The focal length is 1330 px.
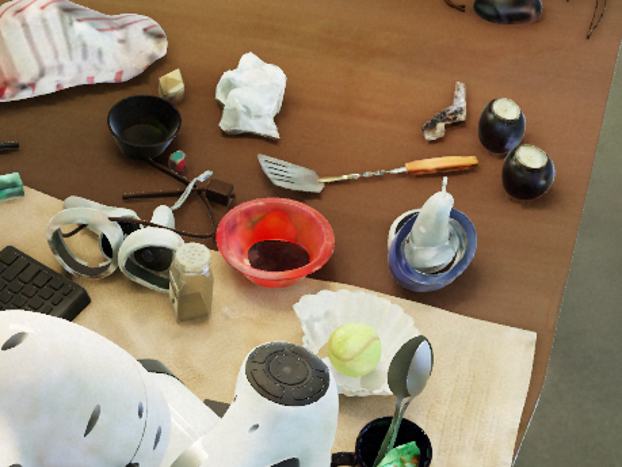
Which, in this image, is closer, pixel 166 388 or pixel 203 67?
pixel 166 388

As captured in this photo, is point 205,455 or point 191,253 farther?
point 191,253

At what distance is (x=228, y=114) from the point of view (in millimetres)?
1812

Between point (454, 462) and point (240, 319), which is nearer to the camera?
point (454, 462)

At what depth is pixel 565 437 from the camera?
96.29 inches

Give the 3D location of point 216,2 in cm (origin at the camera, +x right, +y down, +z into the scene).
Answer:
(-14.3, -34.8, 199.8)

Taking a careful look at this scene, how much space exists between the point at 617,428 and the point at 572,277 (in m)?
0.353

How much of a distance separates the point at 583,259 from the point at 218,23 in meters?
1.085

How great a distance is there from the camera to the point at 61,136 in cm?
180.3

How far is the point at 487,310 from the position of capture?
1.649m

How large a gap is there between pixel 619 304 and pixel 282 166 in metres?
1.105

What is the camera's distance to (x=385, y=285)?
1.666 m

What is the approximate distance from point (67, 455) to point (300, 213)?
939 mm

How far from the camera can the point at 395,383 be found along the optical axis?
1.423 metres

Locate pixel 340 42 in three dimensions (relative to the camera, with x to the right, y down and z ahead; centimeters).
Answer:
(4.4, -28.0, 195.4)

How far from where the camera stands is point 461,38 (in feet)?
6.472

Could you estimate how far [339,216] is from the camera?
1736 mm

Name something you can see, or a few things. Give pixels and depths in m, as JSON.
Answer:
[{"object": "spice shaker jar", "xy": [189, 310], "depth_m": 1.586}, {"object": "white controller", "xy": [134, 251], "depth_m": 1.616}, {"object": "blue tape roll", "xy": [457, 226], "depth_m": 1.652}, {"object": "striped cloth", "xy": [7, 60], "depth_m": 1.796}]
